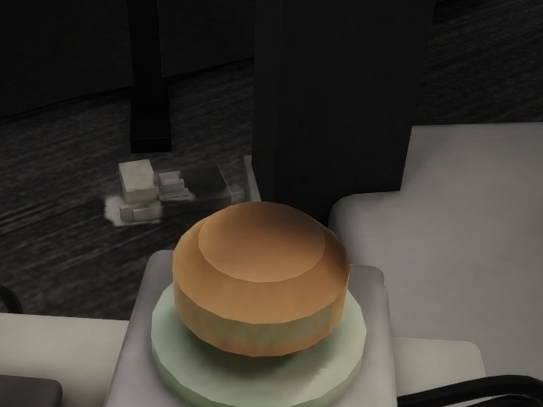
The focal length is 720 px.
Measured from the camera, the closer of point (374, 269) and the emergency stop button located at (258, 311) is the emergency stop button located at (258, 311).
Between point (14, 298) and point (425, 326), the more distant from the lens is point (425, 326).
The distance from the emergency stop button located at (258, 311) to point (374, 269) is 2.5 inches.
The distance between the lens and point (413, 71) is 27.8 inches.
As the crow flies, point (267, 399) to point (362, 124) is 23.5 inches.
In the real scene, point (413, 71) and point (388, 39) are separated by 1.8 inches, point to point.
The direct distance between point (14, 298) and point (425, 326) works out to 17.6 inches.
